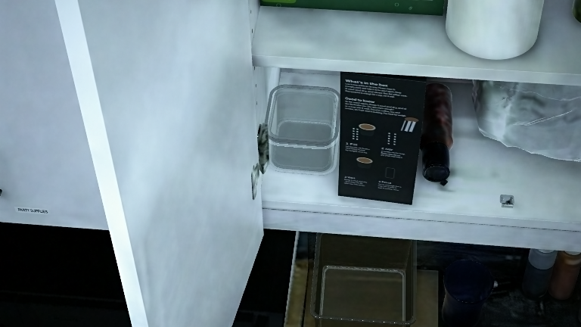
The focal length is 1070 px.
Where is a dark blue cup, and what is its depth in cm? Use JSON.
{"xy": [474, 291], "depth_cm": 201.6}
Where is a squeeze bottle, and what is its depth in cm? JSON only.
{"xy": [539, 272], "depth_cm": 198.7}
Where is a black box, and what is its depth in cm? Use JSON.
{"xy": [364, 171], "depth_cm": 149.4}
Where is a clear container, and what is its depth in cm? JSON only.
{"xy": [293, 124], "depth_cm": 164.7}
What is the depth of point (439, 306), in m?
2.04
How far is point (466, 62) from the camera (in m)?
1.33
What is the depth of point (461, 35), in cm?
132.3
